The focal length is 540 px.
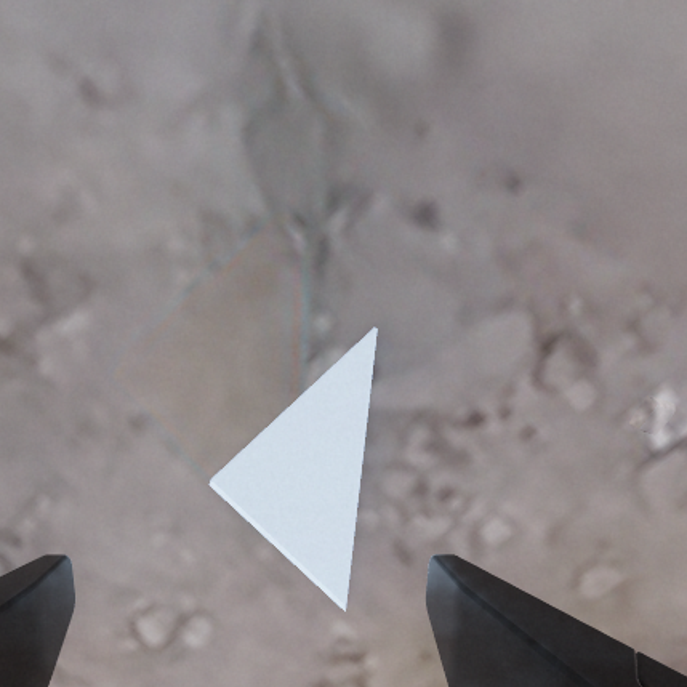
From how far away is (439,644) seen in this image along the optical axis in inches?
3.31

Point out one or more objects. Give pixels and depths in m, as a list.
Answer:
- triangular shard (266, 486): 0.131 m

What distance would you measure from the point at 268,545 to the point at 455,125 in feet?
0.36

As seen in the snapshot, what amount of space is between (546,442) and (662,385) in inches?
1.18

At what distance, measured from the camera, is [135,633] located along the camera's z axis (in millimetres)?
135

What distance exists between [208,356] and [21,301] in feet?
0.15

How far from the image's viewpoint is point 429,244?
0.13 m

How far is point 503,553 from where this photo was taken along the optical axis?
0.15m

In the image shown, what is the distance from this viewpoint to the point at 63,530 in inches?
5.09

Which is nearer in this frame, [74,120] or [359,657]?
[74,120]

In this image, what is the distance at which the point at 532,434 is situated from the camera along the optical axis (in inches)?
5.62

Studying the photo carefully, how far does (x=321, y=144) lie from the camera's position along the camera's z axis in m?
0.13

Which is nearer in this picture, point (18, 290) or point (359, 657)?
point (18, 290)

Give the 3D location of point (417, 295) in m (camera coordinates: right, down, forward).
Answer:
(0.016, -0.010, 0.135)

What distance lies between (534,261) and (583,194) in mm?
17

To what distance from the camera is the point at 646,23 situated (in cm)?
13.4

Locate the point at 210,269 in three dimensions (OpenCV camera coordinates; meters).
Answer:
(-0.032, -0.016, 0.127)
